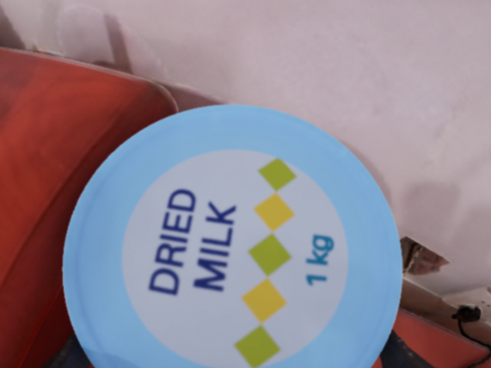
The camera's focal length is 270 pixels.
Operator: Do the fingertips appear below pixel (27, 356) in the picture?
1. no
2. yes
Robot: 1.
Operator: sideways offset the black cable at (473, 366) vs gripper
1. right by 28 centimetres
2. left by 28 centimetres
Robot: 1.
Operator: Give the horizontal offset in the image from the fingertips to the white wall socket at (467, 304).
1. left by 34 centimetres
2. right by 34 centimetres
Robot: 2.
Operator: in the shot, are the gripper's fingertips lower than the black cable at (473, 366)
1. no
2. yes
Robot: 1.
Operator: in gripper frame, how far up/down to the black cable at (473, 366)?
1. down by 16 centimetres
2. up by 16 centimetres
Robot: 1.
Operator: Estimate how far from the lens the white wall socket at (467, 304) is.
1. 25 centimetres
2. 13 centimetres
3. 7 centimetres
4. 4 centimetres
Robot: 1.
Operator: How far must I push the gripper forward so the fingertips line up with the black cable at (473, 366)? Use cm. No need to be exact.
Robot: 3 centimetres
